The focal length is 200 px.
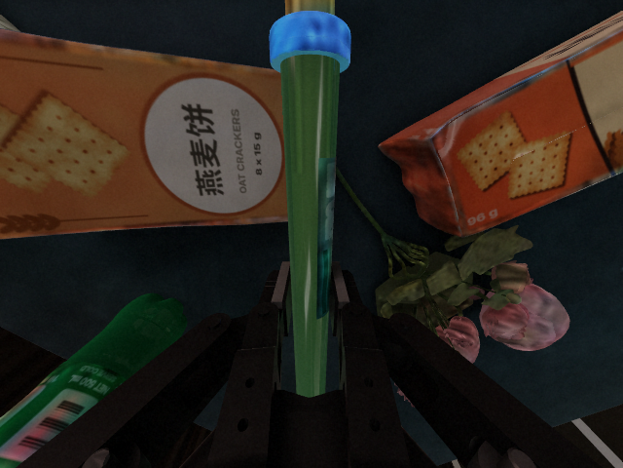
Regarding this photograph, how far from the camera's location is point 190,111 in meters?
0.114

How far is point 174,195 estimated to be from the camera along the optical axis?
12.7cm

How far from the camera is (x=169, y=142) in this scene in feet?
0.382

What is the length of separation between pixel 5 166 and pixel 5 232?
0.121 feet

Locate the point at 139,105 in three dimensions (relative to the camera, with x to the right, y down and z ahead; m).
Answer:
(-0.090, -0.067, 0.106)

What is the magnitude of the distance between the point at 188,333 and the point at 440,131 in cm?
16.6

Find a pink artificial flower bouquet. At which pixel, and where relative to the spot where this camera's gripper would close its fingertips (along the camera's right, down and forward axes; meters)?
[513,306], offset (0.164, 0.031, 0.041)

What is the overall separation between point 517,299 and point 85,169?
29.3 centimetres

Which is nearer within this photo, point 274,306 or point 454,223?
point 274,306

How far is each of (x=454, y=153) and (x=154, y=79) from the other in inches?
6.88

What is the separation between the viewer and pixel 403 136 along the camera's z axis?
14.4cm

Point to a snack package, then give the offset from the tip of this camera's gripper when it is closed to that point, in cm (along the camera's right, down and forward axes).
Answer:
(456, 172), offset (9.5, -6.9, 0.9)

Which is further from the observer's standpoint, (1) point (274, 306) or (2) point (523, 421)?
(1) point (274, 306)

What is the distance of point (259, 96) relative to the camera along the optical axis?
0.397ft

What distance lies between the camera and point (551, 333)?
16.5 centimetres

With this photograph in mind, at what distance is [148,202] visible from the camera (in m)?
0.124

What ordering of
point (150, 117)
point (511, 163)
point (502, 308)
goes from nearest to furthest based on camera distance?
point (150, 117)
point (511, 163)
point (502, 308)

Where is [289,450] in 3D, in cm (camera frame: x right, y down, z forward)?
(-0.5, 5.0, 4.7)

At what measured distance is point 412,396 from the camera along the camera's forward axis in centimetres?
7.4
